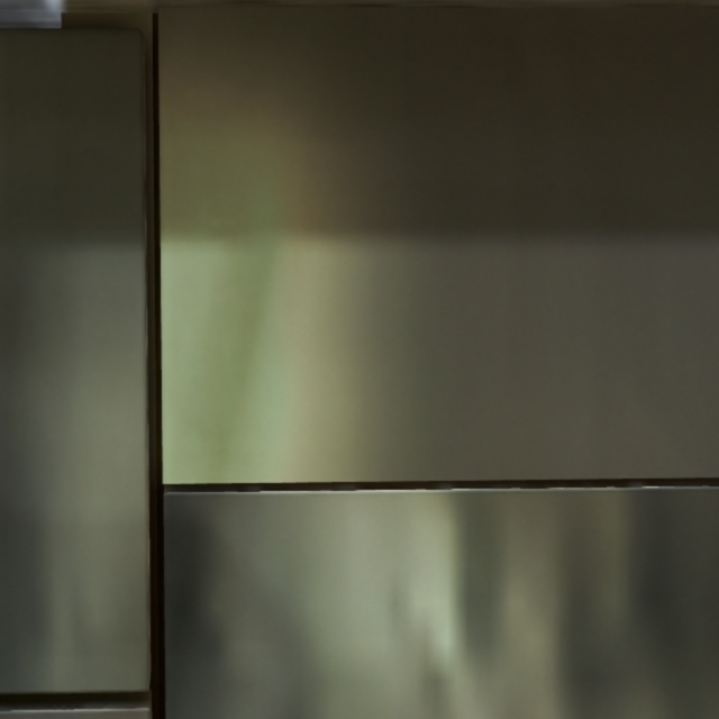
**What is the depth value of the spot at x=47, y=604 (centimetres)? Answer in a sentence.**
Measured from the camera, the spot at x=47, y=604 is 44.7 cm away.

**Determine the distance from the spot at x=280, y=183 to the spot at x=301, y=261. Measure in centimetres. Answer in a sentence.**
The actual distance between the spot at x=280, y=183 and the spot at x=301, y=261 is close to 1.5 cm.

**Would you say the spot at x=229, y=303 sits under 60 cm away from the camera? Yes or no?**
Yes.

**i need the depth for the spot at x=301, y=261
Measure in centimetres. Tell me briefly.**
The depth of the spot at x=301, y=261 is 44.5 cm.

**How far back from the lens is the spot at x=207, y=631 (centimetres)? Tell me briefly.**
The scene depth at the spot at x=207, y=631 is 45.0 cm.

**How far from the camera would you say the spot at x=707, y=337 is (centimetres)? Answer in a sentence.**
Measured from the camera, the spot at x=707, y=337 is 45.2 cm away.

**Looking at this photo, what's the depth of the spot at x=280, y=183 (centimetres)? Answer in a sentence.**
The camera is separated from the spot at x=280, y=183 by 44.3 cm.

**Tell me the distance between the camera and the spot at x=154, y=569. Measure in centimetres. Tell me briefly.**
The depth of the spot at x=154, y=569 is 46.8 cm.

